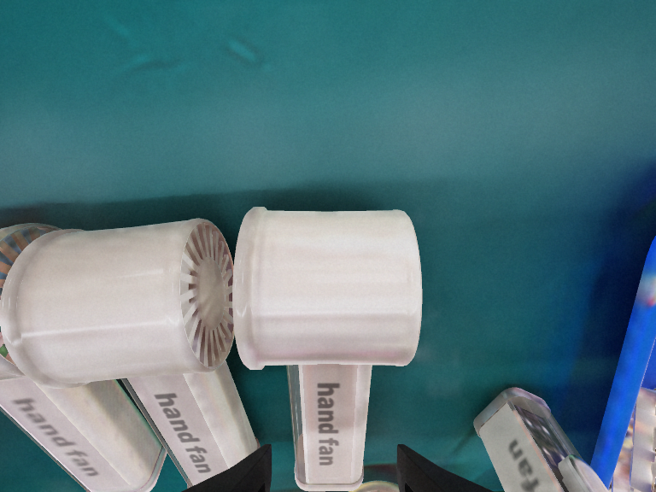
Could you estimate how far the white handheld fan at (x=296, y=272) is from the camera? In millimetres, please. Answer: 106 millimetres
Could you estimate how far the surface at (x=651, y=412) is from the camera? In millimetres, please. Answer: 170 millimetres
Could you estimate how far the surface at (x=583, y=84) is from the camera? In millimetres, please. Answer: 132 millimetres
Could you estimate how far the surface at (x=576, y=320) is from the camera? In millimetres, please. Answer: 177 millimetres
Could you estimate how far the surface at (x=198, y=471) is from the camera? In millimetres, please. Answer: 175 millimetres
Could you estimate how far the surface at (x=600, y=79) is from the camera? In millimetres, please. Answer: 132 millimetres
